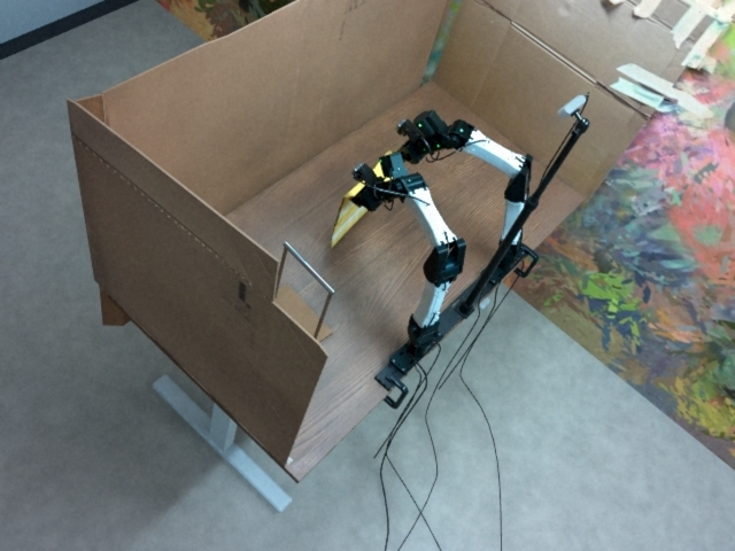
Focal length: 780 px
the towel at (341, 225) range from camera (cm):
257
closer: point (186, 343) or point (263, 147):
point (186, 343)
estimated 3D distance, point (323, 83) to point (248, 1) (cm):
141
